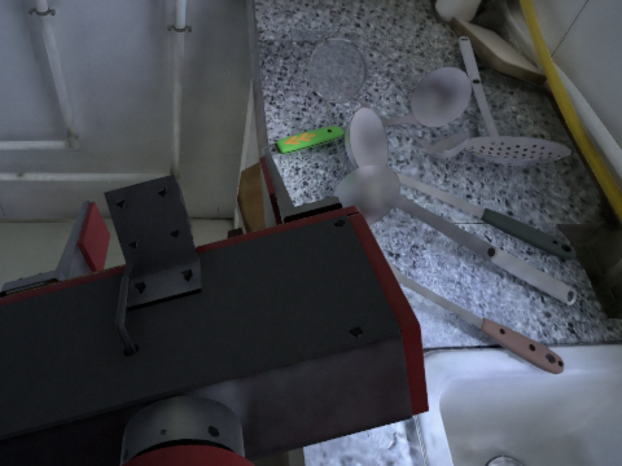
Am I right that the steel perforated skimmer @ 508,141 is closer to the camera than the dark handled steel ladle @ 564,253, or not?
No
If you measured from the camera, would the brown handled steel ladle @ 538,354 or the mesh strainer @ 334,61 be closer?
The brown handled steel ladle
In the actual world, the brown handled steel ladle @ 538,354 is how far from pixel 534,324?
~5 centimetres
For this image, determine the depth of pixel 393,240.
~72 centimetres
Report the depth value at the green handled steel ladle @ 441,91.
~87 centimetres
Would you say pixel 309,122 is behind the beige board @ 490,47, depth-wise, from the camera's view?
No
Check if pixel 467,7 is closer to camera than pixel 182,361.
No
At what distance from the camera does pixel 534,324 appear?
~69 centimetres
